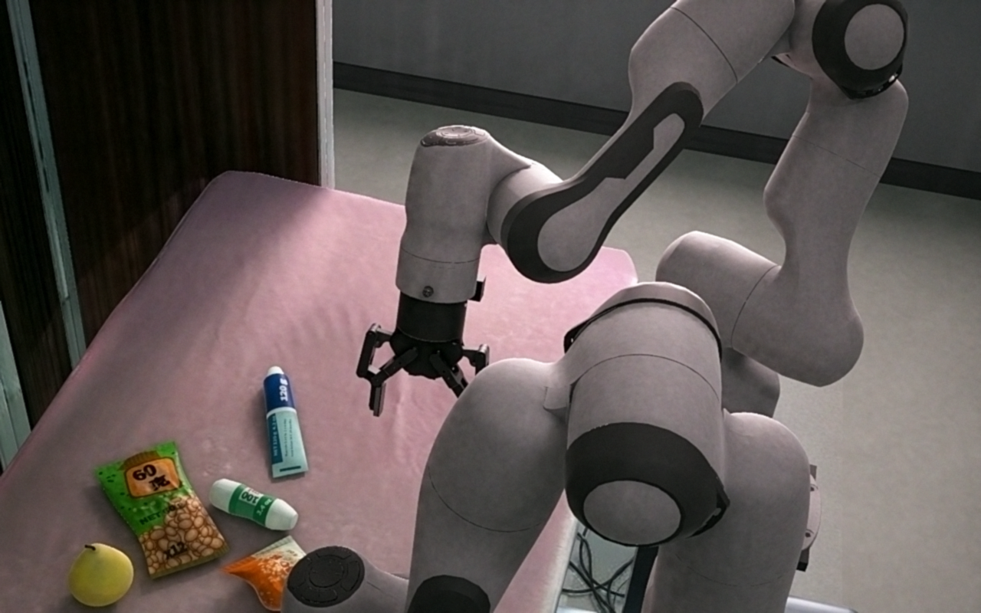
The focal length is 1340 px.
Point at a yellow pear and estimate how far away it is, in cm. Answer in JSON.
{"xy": [100, 582], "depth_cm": 155.9}
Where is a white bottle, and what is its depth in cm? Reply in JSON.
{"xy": [270, 508], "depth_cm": 167.9}
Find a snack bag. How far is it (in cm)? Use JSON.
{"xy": [162, 498], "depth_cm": 168.8}
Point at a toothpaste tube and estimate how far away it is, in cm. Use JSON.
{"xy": [284, 440], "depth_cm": 179.2}
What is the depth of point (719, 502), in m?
0.94
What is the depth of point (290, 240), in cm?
211.9
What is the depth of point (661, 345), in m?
0.97
